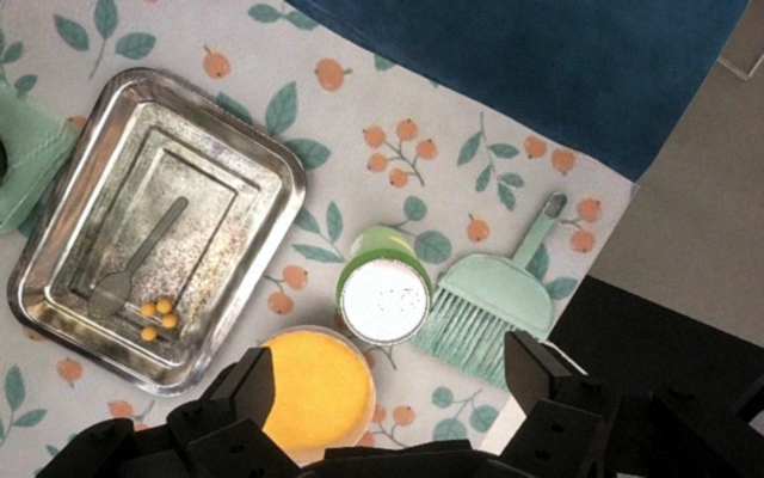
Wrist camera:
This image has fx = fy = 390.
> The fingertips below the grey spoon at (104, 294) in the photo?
Yes.
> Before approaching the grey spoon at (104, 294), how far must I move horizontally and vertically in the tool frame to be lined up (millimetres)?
Left by 252 millimetres, down by 34 millimetres.
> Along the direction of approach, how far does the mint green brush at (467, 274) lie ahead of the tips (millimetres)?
206 millimetres.
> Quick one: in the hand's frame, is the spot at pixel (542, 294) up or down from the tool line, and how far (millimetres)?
Down by 35 millimetres.
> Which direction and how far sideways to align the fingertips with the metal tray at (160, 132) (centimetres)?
Left by 19.1 centimetres.
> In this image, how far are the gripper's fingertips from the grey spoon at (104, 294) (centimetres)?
32.9 centimetres.
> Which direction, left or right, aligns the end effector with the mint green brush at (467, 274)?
Right.
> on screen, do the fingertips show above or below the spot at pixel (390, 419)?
Above.
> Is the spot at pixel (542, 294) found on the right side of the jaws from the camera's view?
Yes.
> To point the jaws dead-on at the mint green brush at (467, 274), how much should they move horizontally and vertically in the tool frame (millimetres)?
Right by 80 millimetres, down by 16 millimetres.
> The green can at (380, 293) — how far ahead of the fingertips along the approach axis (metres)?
0.073 metres.
